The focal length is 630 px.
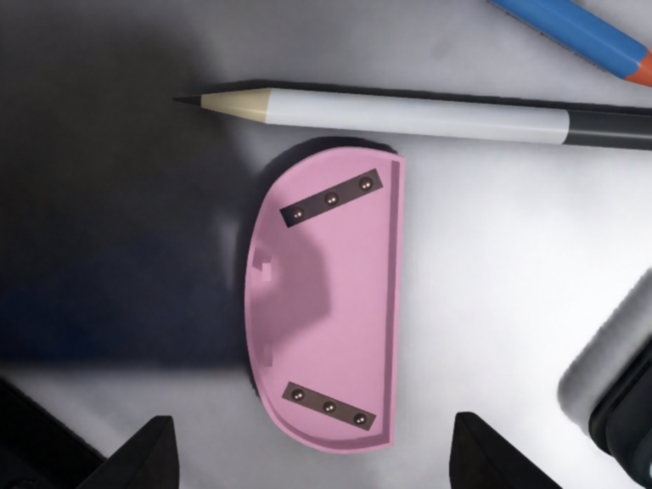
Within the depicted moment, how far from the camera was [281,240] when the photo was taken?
5.45 inches

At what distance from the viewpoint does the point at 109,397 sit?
15.0 centimetres

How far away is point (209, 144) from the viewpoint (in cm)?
13.5

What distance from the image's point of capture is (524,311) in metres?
0.15

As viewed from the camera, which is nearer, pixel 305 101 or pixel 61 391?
pixel 305 101

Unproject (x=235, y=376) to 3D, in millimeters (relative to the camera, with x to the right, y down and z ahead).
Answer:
(-21, 31, 149)

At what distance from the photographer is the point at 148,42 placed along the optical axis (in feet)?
0.42

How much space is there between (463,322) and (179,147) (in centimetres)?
7.5

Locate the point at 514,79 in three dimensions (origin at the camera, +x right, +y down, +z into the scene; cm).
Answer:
(4.0, -3.5, 13.4)

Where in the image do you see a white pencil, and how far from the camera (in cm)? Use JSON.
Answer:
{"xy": [621, 130], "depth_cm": 13.0}

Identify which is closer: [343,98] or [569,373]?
[343,98]

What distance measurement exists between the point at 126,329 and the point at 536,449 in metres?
0.10

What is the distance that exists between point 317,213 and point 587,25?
66 millimetres

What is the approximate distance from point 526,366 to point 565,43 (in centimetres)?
7.3

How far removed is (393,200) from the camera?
5.39 inches

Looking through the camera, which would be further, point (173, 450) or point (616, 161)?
point (616, 161)

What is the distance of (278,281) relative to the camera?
5.55 inches

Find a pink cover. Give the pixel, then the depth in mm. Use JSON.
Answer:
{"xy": [303, 324], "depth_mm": 144}

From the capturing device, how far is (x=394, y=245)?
140 millimetres
